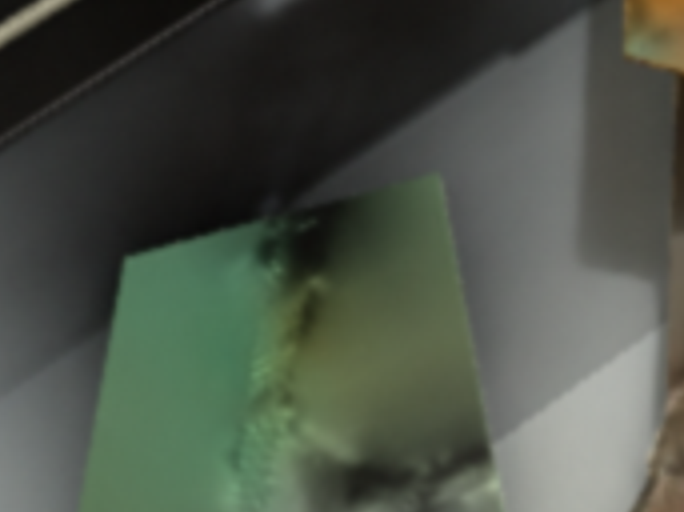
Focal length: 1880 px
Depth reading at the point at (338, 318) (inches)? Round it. I'd say 21 inches.
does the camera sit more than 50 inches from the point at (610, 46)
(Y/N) N
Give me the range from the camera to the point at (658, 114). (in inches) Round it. 22 inches from the camera.
